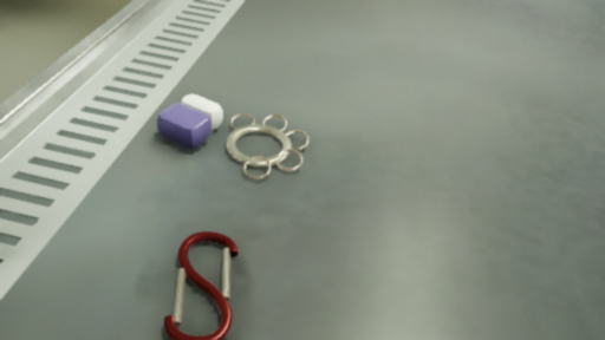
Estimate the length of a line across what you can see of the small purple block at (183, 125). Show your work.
Actual size: about 2.9 cm
Endpoints: (169, 140), (209, 100)
Apparent size = sqrt((209 - 169)^2 + (140 - 100)^2) = 57 px
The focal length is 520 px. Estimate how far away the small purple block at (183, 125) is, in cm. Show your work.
Depth = focal length * actual size / apparent size = 520 * 2.9 / 57 = 26.5 cm
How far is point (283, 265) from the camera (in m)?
0.204
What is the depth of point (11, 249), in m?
0.196
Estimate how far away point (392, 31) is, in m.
0.384
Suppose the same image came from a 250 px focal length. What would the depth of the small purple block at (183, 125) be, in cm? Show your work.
Depth = focal length * actual size / apparent size = 250 * 2.9 / 57 = 12.7 cm
